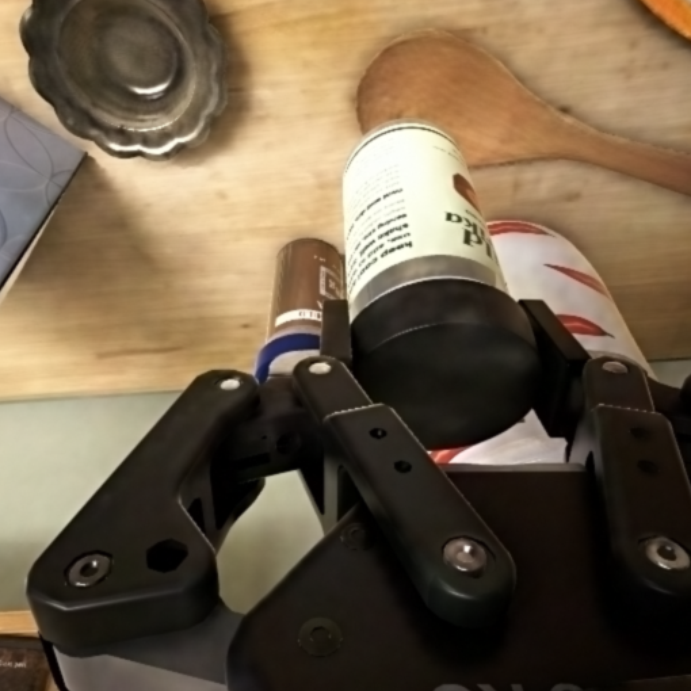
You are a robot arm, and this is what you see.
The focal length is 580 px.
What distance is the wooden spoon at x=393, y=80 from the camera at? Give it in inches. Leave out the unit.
11.5
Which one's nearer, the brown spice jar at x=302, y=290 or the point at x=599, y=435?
point at x=599, y=435
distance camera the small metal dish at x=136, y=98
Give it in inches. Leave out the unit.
11.5
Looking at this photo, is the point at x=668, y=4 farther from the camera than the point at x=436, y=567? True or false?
True
